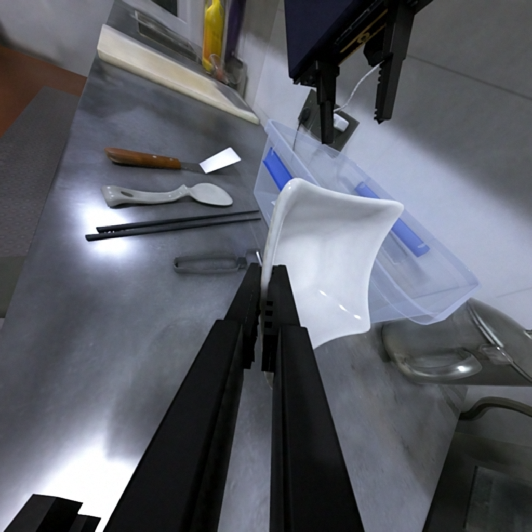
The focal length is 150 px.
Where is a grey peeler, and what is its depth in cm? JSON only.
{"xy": [243, 263], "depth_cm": 24.2}
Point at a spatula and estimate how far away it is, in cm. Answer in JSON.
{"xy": [128, 157], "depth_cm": 26.6}
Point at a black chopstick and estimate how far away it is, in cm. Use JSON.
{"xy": [127, 233], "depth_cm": 20.3}
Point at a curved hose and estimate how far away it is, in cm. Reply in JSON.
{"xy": [496, 402], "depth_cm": 22.5}
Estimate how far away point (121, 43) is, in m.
0.566
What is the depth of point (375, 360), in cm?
25.7
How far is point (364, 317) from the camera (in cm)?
10.4
